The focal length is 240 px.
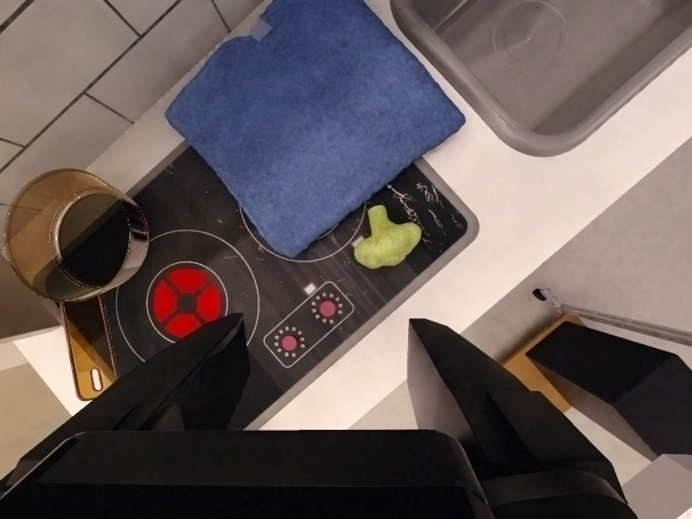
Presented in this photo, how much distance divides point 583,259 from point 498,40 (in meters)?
0.907

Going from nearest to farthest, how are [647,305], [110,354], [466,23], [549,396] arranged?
[110,354] → [466,23] → [549,396] → [647,305]

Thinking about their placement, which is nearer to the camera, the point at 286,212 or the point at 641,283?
the point at 286,212

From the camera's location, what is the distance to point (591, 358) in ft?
1.934

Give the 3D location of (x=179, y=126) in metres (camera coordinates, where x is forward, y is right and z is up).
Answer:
(0.166, -0.113, 0.090)

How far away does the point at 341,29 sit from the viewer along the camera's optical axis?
0.162 metres

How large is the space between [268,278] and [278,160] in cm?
8.2

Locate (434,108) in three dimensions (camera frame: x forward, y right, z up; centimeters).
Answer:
(15.8, 5.7, 9.7)

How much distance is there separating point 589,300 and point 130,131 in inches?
47.01

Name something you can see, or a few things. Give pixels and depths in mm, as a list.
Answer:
- green vegetable [382,250]: 147 mm
- blue folded towel [297,94]: 161 mm
- clear brown toy pan [61,219]: 181 mm

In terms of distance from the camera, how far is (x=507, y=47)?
0.752 feet

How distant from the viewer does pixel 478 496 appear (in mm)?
14

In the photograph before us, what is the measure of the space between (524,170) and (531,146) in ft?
0.051

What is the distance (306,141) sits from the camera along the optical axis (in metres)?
0.160

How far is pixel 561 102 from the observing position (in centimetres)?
22.2

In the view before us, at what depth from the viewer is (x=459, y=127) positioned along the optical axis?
160mm

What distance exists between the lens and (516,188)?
0.564 ft

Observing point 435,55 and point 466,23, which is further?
point 466,23
